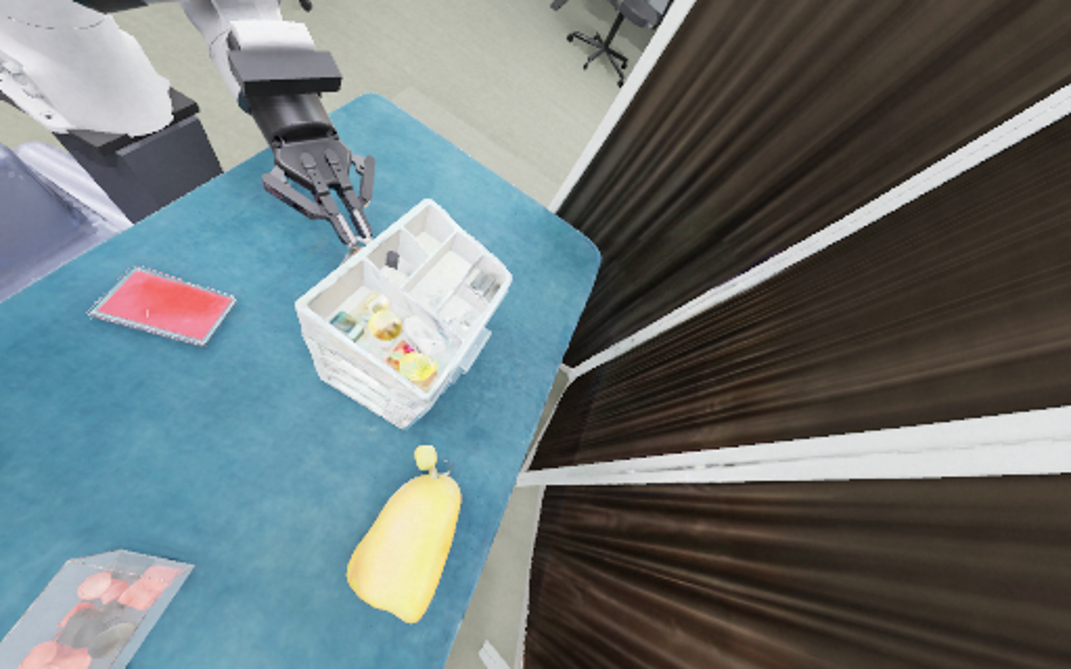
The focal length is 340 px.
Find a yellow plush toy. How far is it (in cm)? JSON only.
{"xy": [411, 580], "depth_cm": 38.8}
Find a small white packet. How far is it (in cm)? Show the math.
Location: (421, 333)
Endpoints: (403, 326), (443, 350)
Apparent size = √((443 − 403)² + (350 − 326)²) = 47 px
Actual size ≈ 5.2 cm
Depth = focal length × actual size ÷ apparent size = 340 × 5.2 ÷ 47 = 37.6 cm
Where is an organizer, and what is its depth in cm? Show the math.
Location: (457, 264)
Endpoints: (332, 385), (476, 241)
Apparent size = √((476 − 332)² + (385 − 241)²) = 204 px
Actual size ≈ 30.6 cm
Depth = focal length × actual size ÷ apparent size = 340 × 30.6 ÷ 204 = 51.0 cm
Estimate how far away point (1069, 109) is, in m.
0.44
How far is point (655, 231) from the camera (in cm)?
84.1
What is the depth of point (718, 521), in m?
0.51
